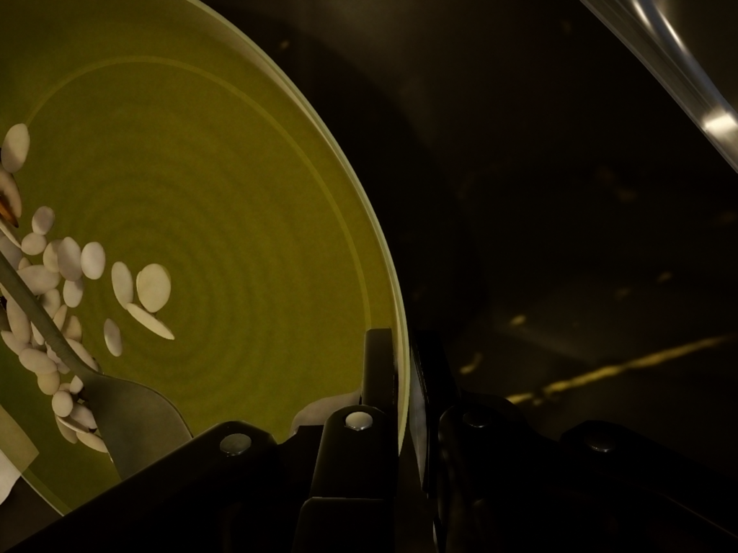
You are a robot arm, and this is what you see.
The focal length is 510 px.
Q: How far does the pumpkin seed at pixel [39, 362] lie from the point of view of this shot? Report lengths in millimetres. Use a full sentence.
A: Looking through the camera, the pumpkin seed at pixel [39, 362] is about 190 millimetres away.
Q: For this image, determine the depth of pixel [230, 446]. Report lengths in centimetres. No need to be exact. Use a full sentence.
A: Pixel [230, 446] has a depth from the camera of 8 centimetres.
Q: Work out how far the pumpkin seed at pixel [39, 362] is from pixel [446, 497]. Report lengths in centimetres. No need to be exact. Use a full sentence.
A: A string stretched from the pumpkin seed at pixel [39, 362] to pixel [446, 497] would measure 17 centimetres.
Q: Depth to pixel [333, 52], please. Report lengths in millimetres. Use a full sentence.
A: The camera sees pixel [333, 52] at a depth of 130 millimetres.
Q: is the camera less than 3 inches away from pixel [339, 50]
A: no
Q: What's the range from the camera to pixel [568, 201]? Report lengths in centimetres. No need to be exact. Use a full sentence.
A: The estimated depth of pixel [568, 201] from the camera is 12 centimetres.
